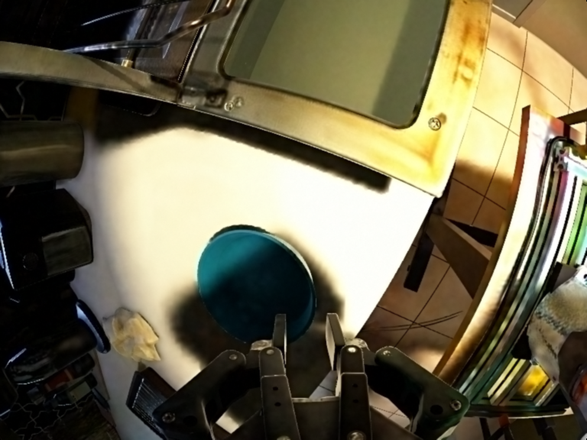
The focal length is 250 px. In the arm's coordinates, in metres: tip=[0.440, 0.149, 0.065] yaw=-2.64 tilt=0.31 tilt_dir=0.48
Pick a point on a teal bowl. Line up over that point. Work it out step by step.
Teal bowl: at (252, 284)
Going straight down, the gripper lands at: (325, 284)
Error right in the picture ≈ -0.075 m
Error up in the picture ≈ -0.009 m
Picture right, in the arm's axes = (cos(yaw), sin(yaw)) = (cos(-2.64), sin(-2.64)) = (-0.877, -0.481)
Picture up, in the arm's axes = (-sin(yaw), cos(yaw)) = (0.481, -0.877)
Move = error right × picture right + error up × picture up = -0.075 × (-0.877, -0.481) + (-0.009) × (0.481, -0.877) = (0.061, 0.044) m
Goal = tip + move = (0.440, 0.149) + (0.061, 0.044) = (0.501, 0.193) m
Distance to move = √(0.061² + 0.044²) = 0.075 m
Already lined up (within 0.02 m)? 0.075 ≥ 0.02, so no
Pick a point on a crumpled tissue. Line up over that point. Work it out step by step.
Crumpled tissue: at (127, 336)
Going straight down, the gripper lands at: (325, 284)
Error right in the picture ≈ -0.323 m
Error up in the picture ≈ -0.155 m
Picture right, in the arm's axes = (cos(yaw), sin(yaw)) = (cos(-2.64), sin(-2.64)) = (-0.877, -0.481)
Picture up, in the arm's axes = (-sin(yaw), cos(yaw)) = (0.481, -0.877)
Move = error right × picture right + error up × picture up = -0.323 × (-0.877, -0.481) + (-0.155) × (0.481, -0.877) = (0.209, 0.291) m
Goal = tip + move = (0.440, 0.149) + (0.209, 0.291) = (0.649, 0.440) m
Distance to move = √(0.209² + 0.291²) = 0.358 m
Already lined up (within 0.02 m)? 0.358 ≥ 0.02, so no
